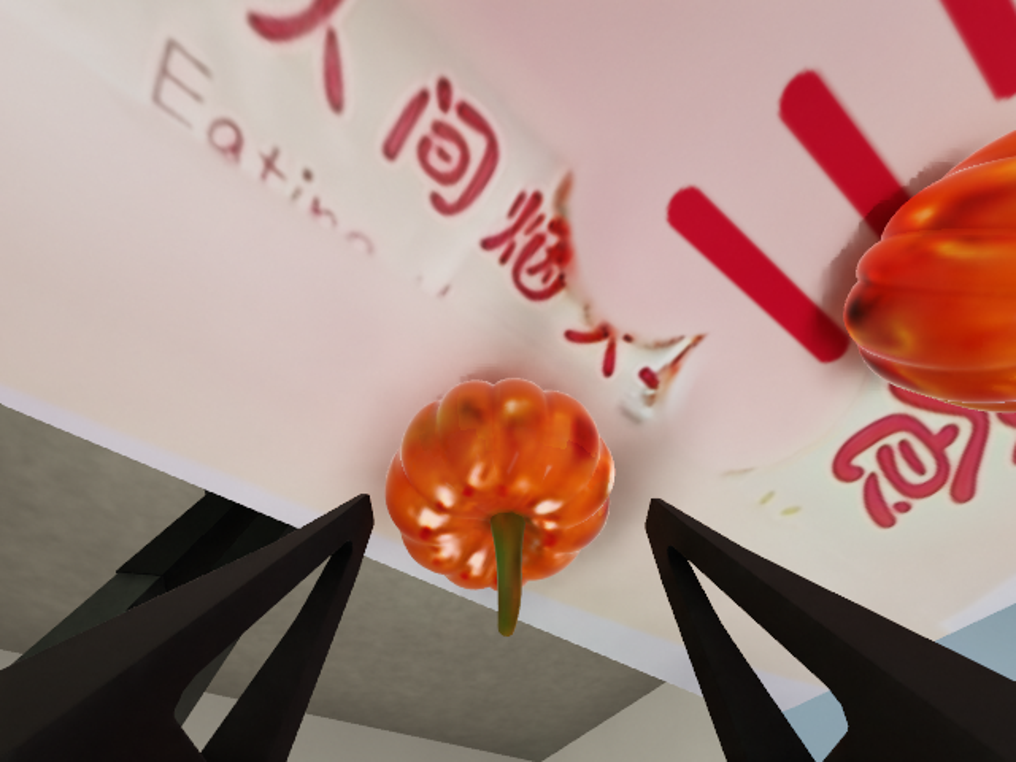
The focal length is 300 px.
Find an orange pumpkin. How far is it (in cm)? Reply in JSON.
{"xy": [469, 473], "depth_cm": 8.8}
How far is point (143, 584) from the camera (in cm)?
35.1
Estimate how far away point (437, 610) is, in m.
1.373
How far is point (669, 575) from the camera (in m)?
0.093
